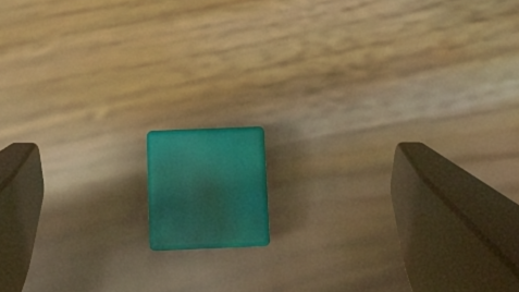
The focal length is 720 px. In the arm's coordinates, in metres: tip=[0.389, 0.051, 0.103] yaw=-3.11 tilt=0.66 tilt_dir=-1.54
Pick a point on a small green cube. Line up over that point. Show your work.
Small green cube: pixel (207, 173)
Going straight down, the gripper lands at: (217, 180)
Offset right in the picture: about -0.002 m
Offset up in the picture: about 0.001 m
Picture right, in the arm's axes = (cos(yaw), sin(yaw)) = (cos(-3.11), sin(-3.11)) = (-1.000, -0.032)
Picture up, in the arm's axes = (-sin(yaw), cos(yaw)) = (0.032, -1.000)
Move = offset right * picture right + offset up * picture up = -0.002 * (-1.000, -0.032) + 0.001 * (0.032, -1.000) = (0.002, -0.001) m
New position = tip + move = (0.389, 0.051) + (0.002, -0.001) = (0.391, 0.050) m
Length of the move = sqrt(0.002^2 + (-0.001)^2) = 0.002 m
Lined up before moving (within 0.02 m)? 0.002 < 0.02, so yes
